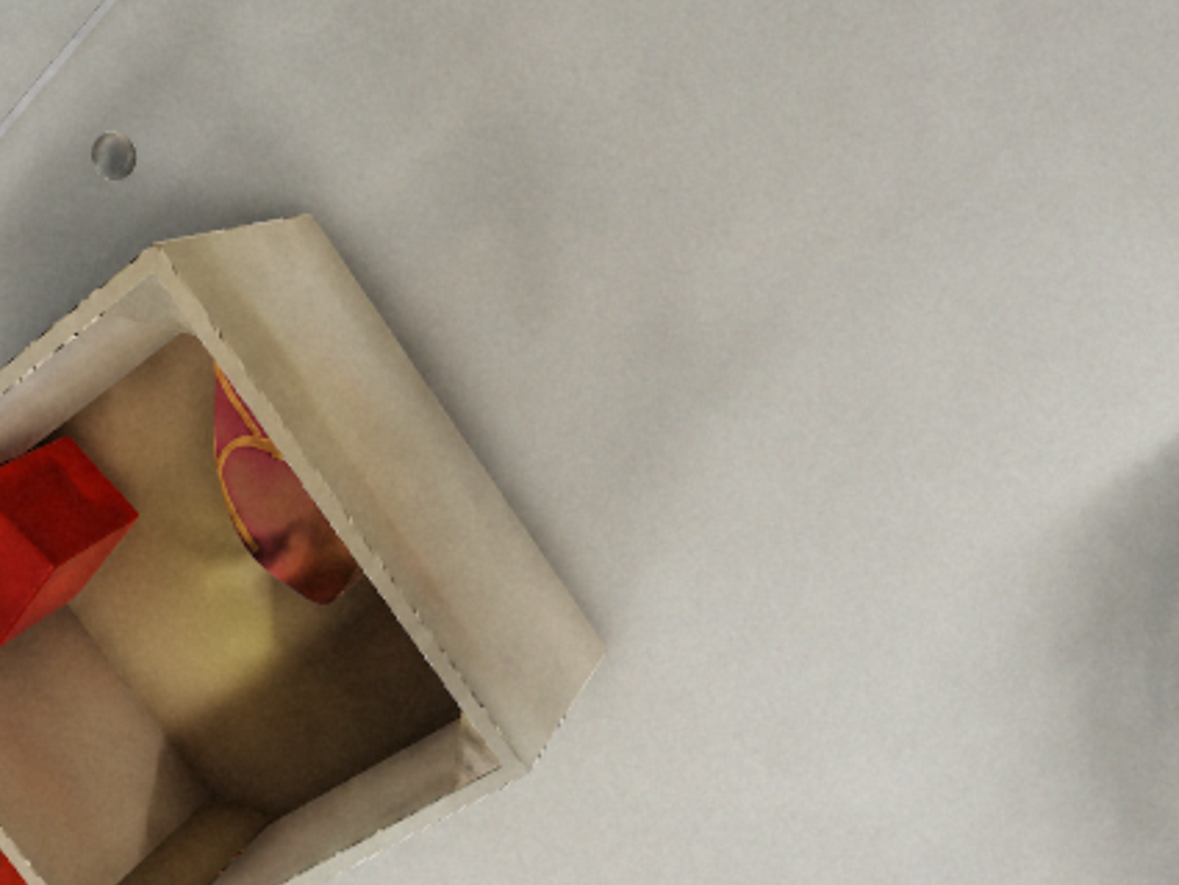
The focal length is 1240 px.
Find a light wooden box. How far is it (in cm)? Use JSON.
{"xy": [98, 769], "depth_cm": 32.8}
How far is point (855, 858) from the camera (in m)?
0.318
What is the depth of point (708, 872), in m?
0.329
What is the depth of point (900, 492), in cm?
29.0
